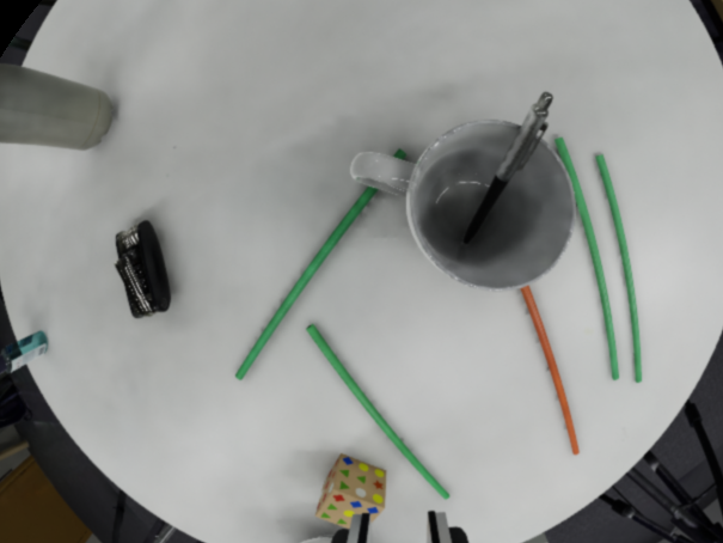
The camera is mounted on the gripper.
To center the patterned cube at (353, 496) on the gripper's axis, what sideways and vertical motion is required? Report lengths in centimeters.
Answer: 4.3 cm left, 9.1 cm down.
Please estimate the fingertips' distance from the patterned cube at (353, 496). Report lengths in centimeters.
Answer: 17.8 cm.
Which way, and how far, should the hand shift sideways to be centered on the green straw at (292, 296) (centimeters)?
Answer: 8.8 cm left.
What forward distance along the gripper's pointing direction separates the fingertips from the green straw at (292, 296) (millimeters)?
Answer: 148 mm.
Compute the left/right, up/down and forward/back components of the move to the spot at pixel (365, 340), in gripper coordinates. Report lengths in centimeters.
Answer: 3.0 cm left, 5.6 cm up, 16.7 cm forward.
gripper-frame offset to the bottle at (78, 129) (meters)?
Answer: 0.311 m left, 0.258 m up, 0.064 m forward.
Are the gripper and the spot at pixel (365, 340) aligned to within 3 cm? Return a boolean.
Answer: False
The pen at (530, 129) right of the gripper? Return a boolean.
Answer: True
